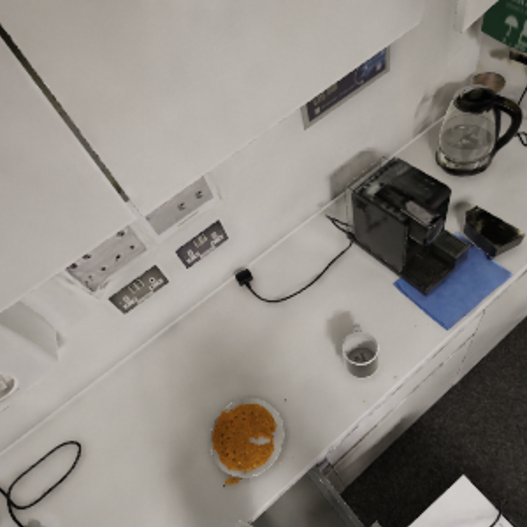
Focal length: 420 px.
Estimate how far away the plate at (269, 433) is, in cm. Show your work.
True span: about 18.5 cm
Edge pixels: (247, 399), (247, 477)
Span in the image = 477 - 399 = 78 px
Depth = focal length * true span / span in the image = 420 * 18.5 / 78 = 99.6 cm
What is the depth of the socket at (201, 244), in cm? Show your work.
True span: about 14.7 cm
Edge pixels: (181, 259), (224, 228)
Span in the image = sqrt((224 - 181)^2 + (259 - 228)^2) = 53 px
Depth = focal length * true span / span in the image = 420 * 14.7 / 53 = 116.5 cm
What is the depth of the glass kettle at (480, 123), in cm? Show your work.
True span: about 26.2 cm
Edge pixels: (455, 175), (496, 93)
Span in the image = sqrt((496 - 455)^2 + (175 - 93)^2) = 92 px
Depth = focal length * true span / span in the image = 420 * 26.2 / 92 = 119.6 cm
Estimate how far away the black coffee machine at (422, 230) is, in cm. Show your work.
True span: about 37.0 cm
Edge pixels: (354, 179), (463, 261)
Span in the image = sqrt((463 - 354)^2 + (261 - 179)^2) = 136 px
Depth = focal length * true span / span in the image = 420 * 37.0 / 136 = 114.3 cm
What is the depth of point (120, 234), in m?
0.972
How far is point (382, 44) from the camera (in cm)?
72.6
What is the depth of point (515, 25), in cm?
114.1
